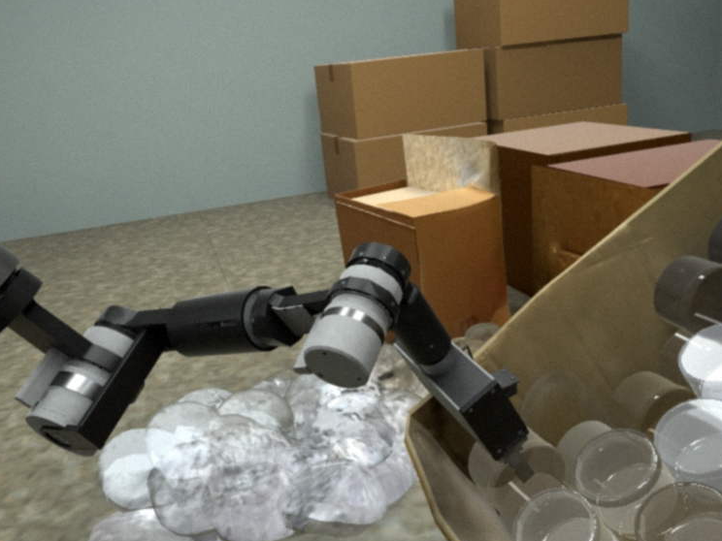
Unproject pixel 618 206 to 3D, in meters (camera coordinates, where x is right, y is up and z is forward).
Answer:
(0.456, 0.114, 1.206)

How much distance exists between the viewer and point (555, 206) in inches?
54.35

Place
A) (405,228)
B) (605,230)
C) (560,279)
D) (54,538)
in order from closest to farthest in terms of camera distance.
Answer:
(560,279) < (54,538) < (605,230) < (405,228)

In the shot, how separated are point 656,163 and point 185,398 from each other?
97.6 cm

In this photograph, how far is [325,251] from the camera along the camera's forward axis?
2333mm

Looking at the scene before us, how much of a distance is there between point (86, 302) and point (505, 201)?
1266 millimetres

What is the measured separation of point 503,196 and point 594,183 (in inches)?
20.15

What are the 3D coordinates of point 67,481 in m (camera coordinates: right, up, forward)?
(-0.492, -0.354, 1.146)

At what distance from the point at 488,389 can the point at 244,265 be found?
5.713 ft

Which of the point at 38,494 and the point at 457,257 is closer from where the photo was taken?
the point at 38,494

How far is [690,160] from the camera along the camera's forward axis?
1.315 metres

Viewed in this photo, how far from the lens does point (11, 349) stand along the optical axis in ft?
5.759

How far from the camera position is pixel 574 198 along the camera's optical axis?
1320mm

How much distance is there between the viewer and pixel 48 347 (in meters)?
0.706

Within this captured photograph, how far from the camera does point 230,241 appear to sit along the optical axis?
2.598m

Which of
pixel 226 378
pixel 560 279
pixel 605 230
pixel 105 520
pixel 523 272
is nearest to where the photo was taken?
pixel 560 279

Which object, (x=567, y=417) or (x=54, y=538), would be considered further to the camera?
(x=54, y=538)

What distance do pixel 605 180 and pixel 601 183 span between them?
0.040 feet

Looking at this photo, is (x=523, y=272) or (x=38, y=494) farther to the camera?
(x=523, y=272)

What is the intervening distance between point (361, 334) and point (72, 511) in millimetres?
771

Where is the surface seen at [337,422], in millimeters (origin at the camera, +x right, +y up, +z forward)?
(-34, -217, 977)

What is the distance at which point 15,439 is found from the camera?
51.23 inches

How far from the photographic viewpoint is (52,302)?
210.4cm
